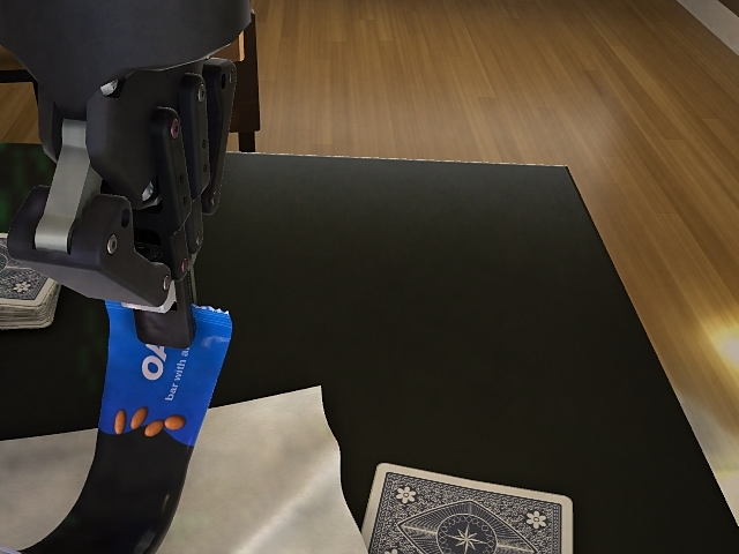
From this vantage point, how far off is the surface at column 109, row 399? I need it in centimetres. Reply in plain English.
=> It's roughly 30.6cm from the lens.
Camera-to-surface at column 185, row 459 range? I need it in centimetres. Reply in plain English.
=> The camera is 29.7cm from the surface at column 185, row 459.
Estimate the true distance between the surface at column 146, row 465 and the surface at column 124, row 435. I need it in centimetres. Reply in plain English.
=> It comes to 1.5cm.
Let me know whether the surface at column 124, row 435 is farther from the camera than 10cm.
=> yes
